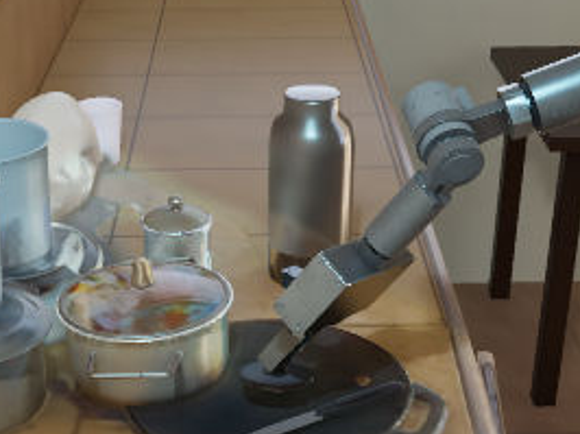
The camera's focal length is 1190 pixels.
Operator: How much farther from the camera is the spot at pixel (548, 345) than the glass lid at pixel (182, 286) in metres? Reply in plain English.
Robot: The depth gap between the glass lid at pixel (182, 286) and the farther spot at pixel (548, 345) is 1.73 m.
Operator: How much farther from the camera is the spot at pixel (572, 238) than the spot at pixel (11, 271) in metres? Reply in plain English.
Robot: The depth gap between the spot at pixel (11, 271) and the farther spot at pixel (572, 238) is 1.47 m.
Operator: How much farther from the camera is the spot at pixel (310, 223) than the spot at pixel (16, 315) in metres? Reply in plain English.
Robot: The depth gap between the spot at pixel (16, 315) and the farther spot at pixel (310, 223) is 0.27 m.
Operator: distance between the glass lid at pixel (182, 286) and the spot at pixel (35, 203) in metres? Reply in plain English.
Robot: distance from the glass lid at pixel (182, 286) to the spot at pixel (35, 203) is roughly 0.22 m
Operator: 1 m: is the spot at pixel (35, 203) farther than that from the camera?
Robot: Yes.
Operator: Find the real distance, not the image one, between the spot at pixel (548, 345) and the spot at pixel (572, 238). Give it in metres. Reply in plain English.
Robot: The spot at pixel (548, 345) and the spot at pixel (572, 238) sit about 0.30 m from each other.
Operator: Less than 1 m between the lens and the spot at pixel (59, 278)?
Robot: No.
